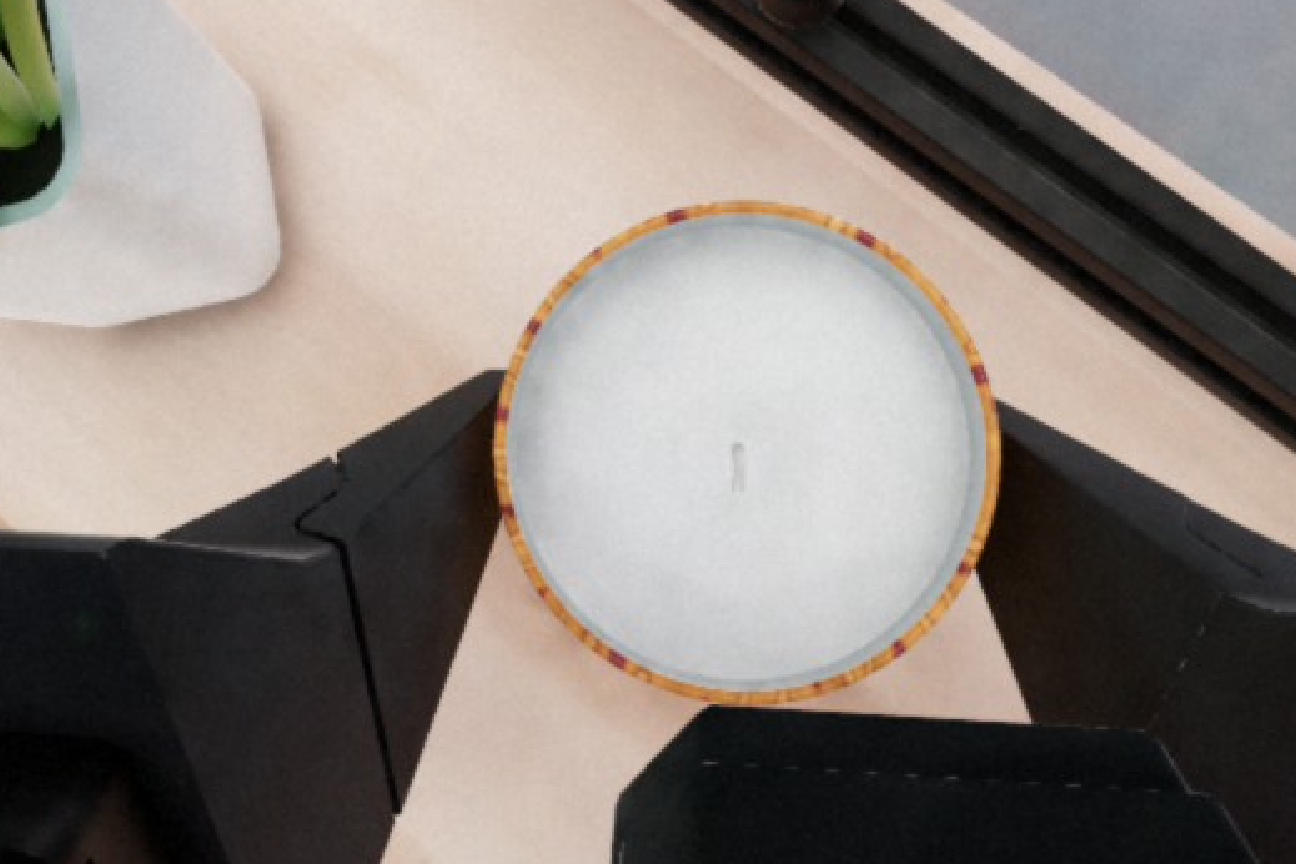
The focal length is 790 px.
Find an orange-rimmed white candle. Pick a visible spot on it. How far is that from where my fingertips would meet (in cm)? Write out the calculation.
Where the fingertips would meet: at (728, 420), depth ≈ 11.7 cm
Orange-rimmed white candle: at (700, 383), depth ≈ 9.9 cm
Ahead = object depth - fingertip depth = 9.9 - 11.7 = -1.8 cm
Right of the fingertips ≈ -0.5 cm
Down from the fingertips ≈ -0.5 cm
Total distance = √(ahead² + right² + down²) = √((-1.8)² + (-0.5)² + (-0.5)²) = 1.9 cm
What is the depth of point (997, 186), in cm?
15.5
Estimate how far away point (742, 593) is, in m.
0.096
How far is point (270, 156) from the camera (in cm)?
18.6
